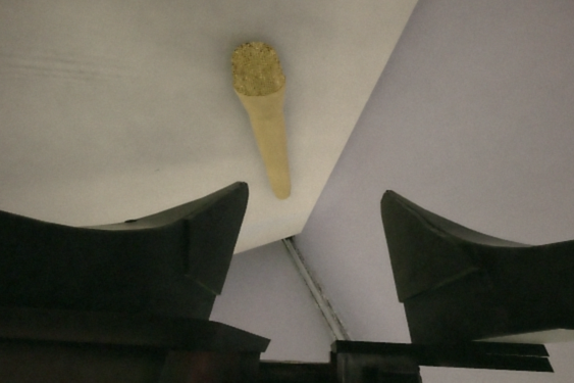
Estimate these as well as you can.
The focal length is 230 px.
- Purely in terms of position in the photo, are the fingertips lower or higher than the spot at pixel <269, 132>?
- Lower.
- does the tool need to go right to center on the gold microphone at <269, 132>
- No.
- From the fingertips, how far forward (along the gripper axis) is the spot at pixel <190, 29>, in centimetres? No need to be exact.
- ~12cm.
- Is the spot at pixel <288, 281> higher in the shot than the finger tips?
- No.
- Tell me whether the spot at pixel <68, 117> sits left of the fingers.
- Yes.
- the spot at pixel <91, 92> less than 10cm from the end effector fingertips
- No.
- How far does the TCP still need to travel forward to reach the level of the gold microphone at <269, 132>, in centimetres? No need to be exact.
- ~11cm.
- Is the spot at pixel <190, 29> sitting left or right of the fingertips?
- Left.
